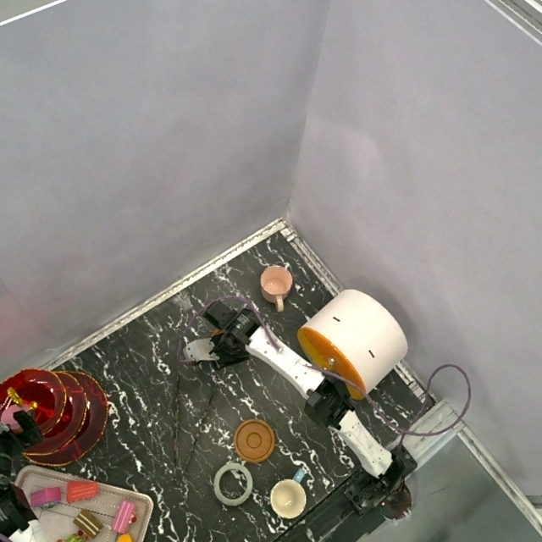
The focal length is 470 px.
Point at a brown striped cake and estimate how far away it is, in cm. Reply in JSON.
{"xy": [83, 523], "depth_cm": 113.2}
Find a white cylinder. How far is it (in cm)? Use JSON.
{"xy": [346, 342], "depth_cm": 112.6}
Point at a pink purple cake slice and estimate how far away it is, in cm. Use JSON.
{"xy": [50, 494], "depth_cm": 114.1}
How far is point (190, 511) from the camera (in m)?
1.183
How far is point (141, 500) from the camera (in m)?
1.181
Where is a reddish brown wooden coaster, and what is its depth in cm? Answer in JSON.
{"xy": [254, 444], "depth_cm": 125.4}
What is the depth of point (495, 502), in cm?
123.8
